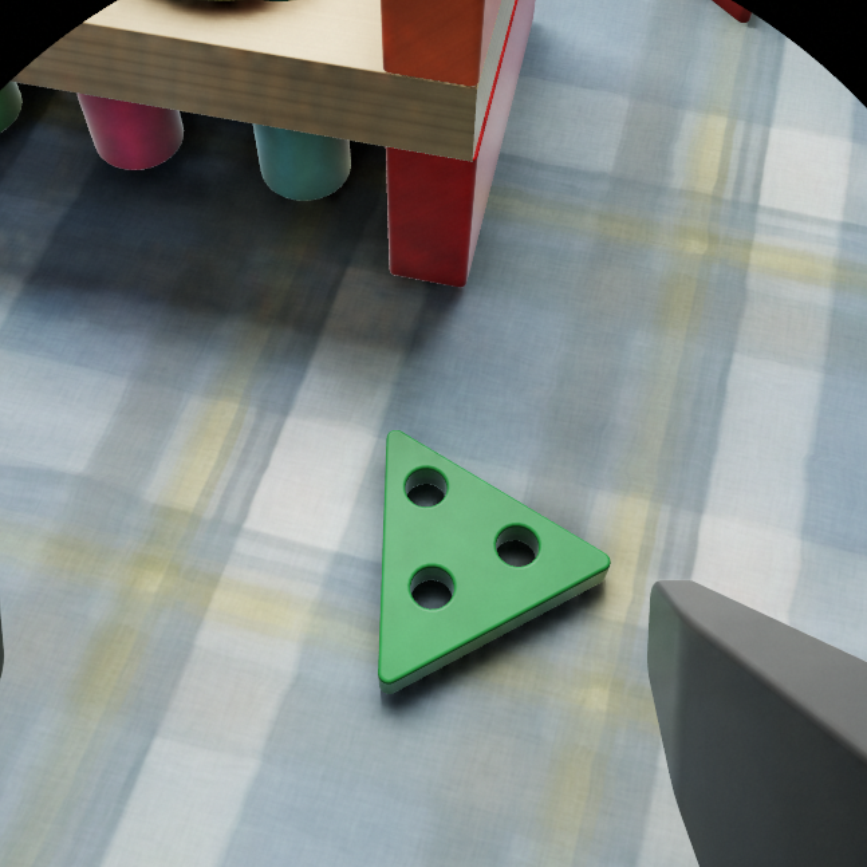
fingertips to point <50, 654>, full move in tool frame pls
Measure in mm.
62 mm to the left, 51 mm down, 92 mm forward
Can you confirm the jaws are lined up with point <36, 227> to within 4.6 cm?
No
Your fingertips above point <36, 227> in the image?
No
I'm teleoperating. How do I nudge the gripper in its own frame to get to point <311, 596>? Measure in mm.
12 mm to the left, 44 mm down, 101 mm forward
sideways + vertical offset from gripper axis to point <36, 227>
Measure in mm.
83 mm to the left, 22 mm up
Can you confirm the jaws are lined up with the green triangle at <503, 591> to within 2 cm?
No
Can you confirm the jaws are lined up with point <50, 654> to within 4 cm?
No
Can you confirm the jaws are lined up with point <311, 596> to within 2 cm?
No
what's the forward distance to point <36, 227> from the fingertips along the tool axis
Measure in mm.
164 mm
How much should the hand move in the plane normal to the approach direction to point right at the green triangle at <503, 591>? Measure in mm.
25 mm to the right, 39 mm down
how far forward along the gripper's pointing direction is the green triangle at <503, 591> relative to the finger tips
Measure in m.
0.094 m
